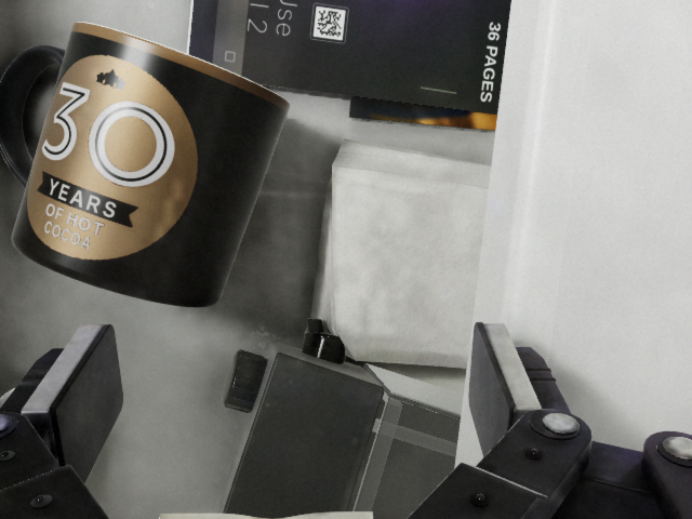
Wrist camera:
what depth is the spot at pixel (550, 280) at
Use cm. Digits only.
18.0
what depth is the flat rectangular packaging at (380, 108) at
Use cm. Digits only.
36.4
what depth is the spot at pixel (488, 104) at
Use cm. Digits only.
36.7
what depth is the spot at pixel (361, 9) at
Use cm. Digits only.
35.6
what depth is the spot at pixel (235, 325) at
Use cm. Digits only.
36.8
